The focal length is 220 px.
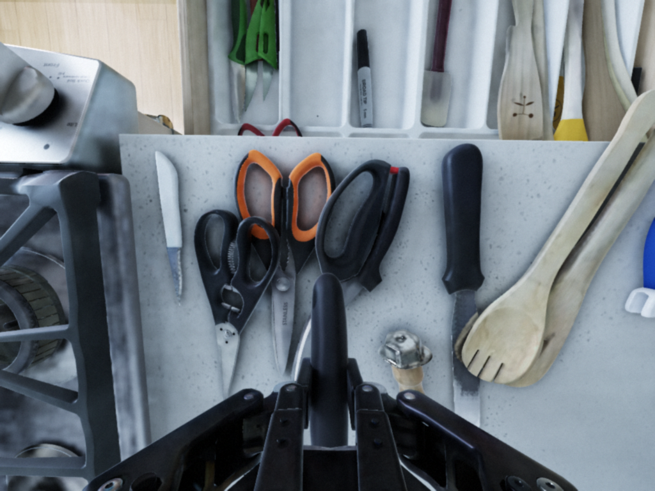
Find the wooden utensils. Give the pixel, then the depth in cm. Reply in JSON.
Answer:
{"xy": [518, 329], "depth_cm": 21.2}

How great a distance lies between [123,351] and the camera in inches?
8.54

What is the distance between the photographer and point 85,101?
0.19 meters

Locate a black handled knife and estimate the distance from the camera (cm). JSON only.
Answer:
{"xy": [458, 185], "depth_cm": 19.0}

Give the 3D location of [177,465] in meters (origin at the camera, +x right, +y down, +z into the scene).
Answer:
(-0.045, 0.066, 0.066)

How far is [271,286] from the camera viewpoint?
0.726 feet

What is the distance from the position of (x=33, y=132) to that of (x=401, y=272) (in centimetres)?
34.0

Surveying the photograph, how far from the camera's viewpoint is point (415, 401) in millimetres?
97

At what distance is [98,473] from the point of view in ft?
0.65

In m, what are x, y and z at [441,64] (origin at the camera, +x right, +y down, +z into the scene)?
(0.168, -0.269, 0.328)

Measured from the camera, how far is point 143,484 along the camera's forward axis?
0.06 meters

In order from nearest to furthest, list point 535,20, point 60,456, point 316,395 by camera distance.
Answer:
point 316,395, point 60,456, point 535,20

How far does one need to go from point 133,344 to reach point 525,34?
0.61 meters

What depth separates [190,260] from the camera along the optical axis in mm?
219

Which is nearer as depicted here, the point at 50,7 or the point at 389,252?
the point at 389,252

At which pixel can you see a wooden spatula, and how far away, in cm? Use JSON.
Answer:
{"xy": [517, 72], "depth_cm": 30.1}

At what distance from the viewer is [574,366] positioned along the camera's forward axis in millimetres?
230

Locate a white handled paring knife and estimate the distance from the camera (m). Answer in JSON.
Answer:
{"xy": [165, 167], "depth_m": 0.200}

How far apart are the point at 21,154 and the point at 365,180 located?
11.18 inches

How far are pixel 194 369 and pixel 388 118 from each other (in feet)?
1.38

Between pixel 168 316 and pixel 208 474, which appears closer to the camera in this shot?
pixel 208 474

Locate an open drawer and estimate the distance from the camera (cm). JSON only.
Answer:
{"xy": [194, 88], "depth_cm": 26.9}
